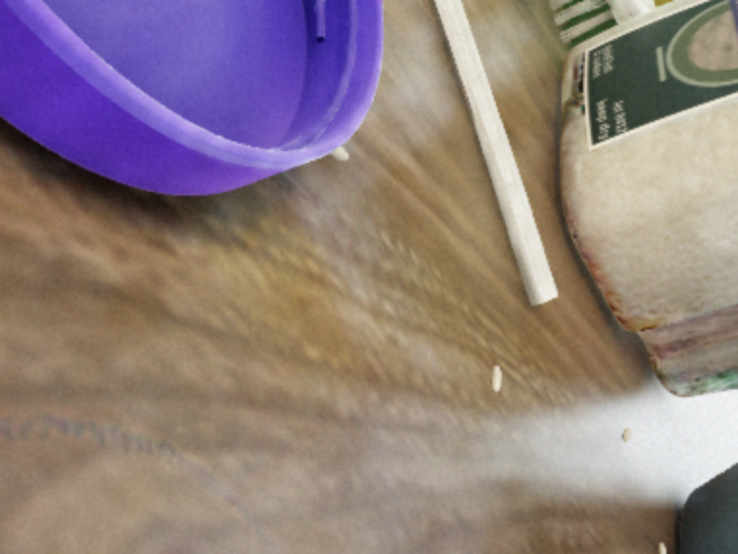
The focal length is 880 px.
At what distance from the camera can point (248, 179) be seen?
0.108 meters

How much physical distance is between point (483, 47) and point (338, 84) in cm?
12.2

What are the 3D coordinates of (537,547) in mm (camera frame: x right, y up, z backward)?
(33, -54, -185)

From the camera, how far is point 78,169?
9.8 cm

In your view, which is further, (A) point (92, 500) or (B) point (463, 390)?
(B) point (463, 390)

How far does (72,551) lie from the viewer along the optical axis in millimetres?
84

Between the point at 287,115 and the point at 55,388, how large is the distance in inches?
2.45

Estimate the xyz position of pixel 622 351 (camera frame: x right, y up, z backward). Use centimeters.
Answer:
(7.7, -2.3, -28.5)

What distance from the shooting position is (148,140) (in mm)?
89

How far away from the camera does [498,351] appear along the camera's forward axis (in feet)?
0.641

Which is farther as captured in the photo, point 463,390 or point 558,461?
point 558,461

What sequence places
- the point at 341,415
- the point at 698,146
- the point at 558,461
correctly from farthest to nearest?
the point at 698,146 → the point at 558,461 → the point at 341,415

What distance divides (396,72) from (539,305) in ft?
0.242

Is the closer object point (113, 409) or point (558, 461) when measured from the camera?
point (113, 409)

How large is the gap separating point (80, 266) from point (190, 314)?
18mm

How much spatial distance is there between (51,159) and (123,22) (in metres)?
0.022

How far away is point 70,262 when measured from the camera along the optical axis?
0.306ft

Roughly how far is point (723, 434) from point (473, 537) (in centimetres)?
26.0

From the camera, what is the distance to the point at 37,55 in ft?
0.257

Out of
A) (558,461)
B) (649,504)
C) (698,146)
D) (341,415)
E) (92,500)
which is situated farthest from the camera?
(649,504)

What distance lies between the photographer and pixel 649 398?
29.8 cm

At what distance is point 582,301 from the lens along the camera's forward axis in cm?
26.1

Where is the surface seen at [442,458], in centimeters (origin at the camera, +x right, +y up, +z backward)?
(1.3, -3.2, -15.9)
